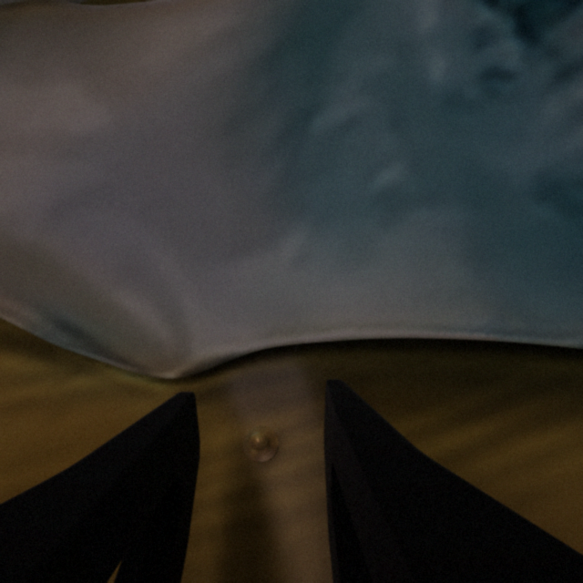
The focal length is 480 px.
Operator: Using depth, how far is the spot at x=344, y=331 from the spot at x=454, y=440?
Robot: 3.5 cm
Operator: How far apart, point to point, are the spot at x=11, y=203 and the spot at x=218, y=419?
Robot: 8.6 cm
Operator: What distance is the spot at x=11, y=203 from the camera at?
Robot: 13.9 cm
